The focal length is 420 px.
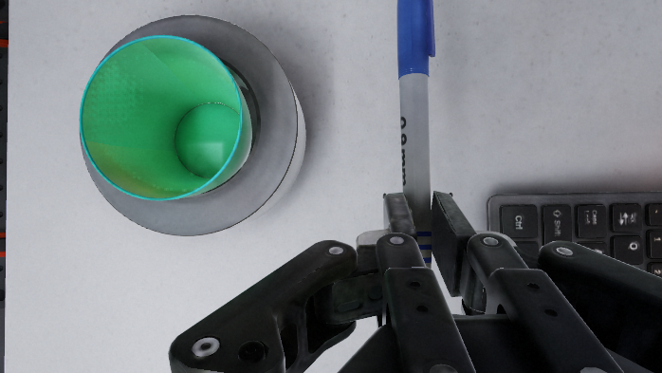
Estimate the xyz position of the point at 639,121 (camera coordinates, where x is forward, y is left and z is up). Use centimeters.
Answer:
(26.8, -19.1, 4.0)

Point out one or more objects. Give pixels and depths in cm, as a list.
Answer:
- green cup [160, 125]: 25.8 cm

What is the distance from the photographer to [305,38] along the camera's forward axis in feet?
0.900

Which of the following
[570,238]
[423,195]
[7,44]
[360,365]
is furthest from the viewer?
[7,44]

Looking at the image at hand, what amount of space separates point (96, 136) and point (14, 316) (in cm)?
16.1

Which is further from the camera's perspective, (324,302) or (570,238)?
(570,238)

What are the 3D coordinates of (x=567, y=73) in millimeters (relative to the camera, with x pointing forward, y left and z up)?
(270, -148, 71)

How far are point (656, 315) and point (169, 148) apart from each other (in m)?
0.249

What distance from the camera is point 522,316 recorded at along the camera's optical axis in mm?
88

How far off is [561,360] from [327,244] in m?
0.066

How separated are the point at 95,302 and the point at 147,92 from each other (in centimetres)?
14.3

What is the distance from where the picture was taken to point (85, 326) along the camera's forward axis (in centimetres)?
27.3

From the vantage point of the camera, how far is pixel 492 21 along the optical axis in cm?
27.2

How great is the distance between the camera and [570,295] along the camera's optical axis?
0.387 ft

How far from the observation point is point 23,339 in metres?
0.274

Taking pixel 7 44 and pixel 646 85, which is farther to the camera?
pixel 7 44

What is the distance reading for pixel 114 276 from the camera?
273mm

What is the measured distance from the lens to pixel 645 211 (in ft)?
0.818
